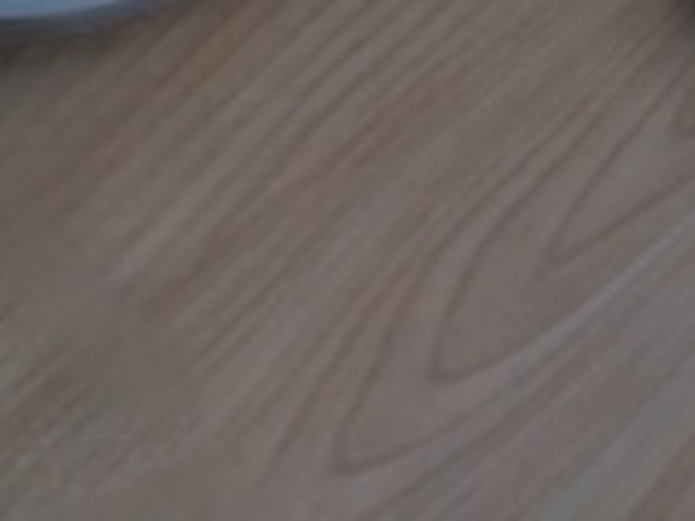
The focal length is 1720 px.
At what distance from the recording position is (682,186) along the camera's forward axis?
1.202 ft

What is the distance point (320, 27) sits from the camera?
1.071 feet

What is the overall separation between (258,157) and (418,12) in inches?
2.03

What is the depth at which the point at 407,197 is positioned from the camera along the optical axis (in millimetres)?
327

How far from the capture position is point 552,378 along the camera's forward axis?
33.4cm

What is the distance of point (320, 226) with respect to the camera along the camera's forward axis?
0.315m

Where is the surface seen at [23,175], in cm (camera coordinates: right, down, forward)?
(-5.4, -1.4, 28.6)

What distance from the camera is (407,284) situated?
0.322 meters

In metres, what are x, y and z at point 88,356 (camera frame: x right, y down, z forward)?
(-0.043, 0.016, 0.284)

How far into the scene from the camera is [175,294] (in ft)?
0.969

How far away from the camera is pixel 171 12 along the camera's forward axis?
0.310 m

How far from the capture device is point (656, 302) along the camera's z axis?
354mm

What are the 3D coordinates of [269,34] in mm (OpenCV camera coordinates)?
(-15, -42, 320)
